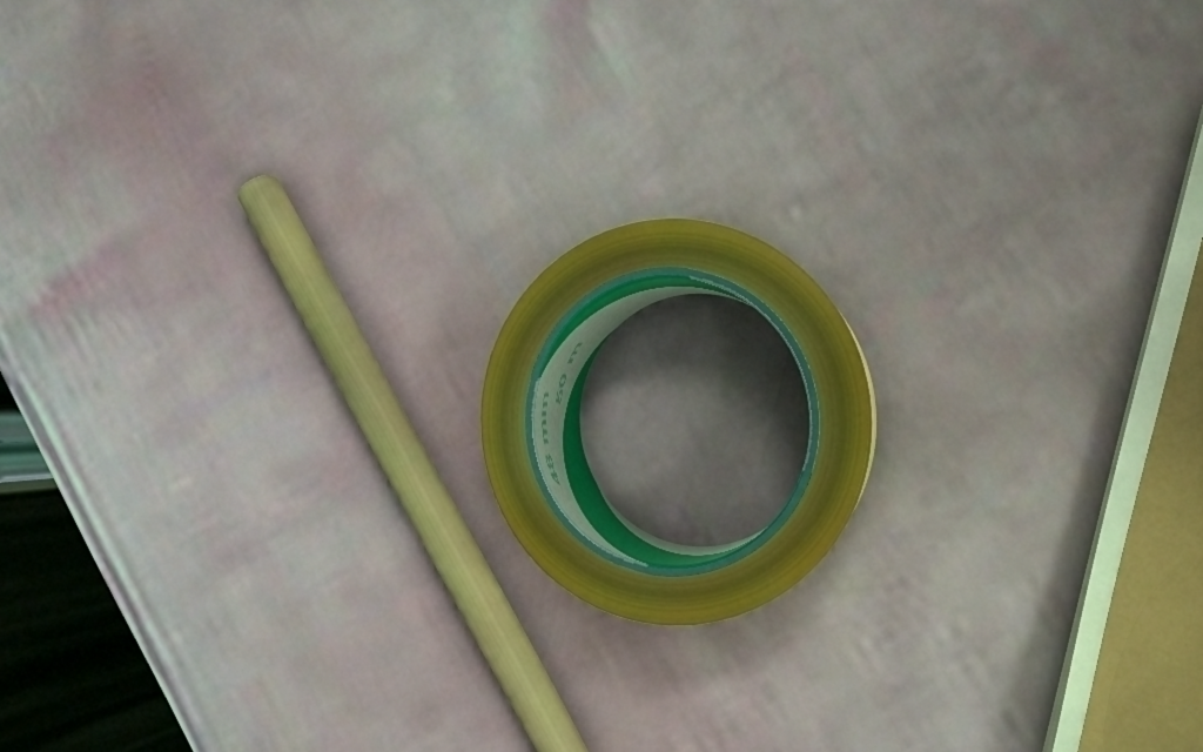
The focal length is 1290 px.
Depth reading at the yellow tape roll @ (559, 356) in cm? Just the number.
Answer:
35.0
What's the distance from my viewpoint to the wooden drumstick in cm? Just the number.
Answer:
38.7
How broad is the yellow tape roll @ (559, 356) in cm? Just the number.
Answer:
10.3
